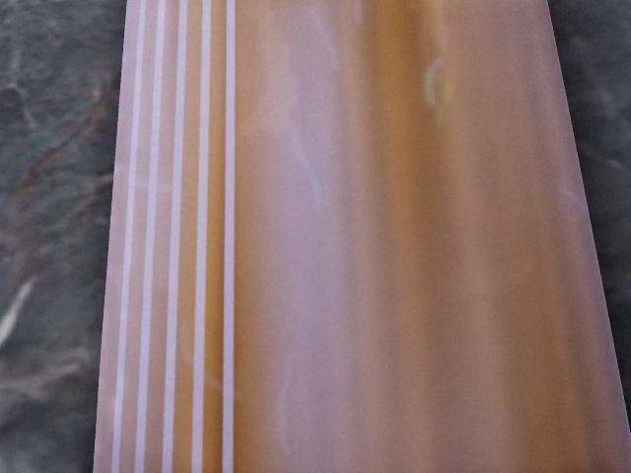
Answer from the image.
Tell me how far into the scene point [134, 344] sits, measured from the camera. Answer: 9.6 centimeters
distance from camera to point [236, 63]? Answer: 10.5 centimeters
Ranking point [92, 360] and point [360, 403] by distance from the camera, which comes out farther? Answer: Point [92, 360]
I need to know: is point [82, 362] over 17 centimeters from the camera? Answer: No
How far is point [85, 279] from where the picture was taken? Answer: 12.3 centimeters
Now find how far point [134, 344] is from point [360, 403]. Answer: 3.4 centimeters
Point [508, 437] is how far from the camera? Answer: 8.6 centimeters
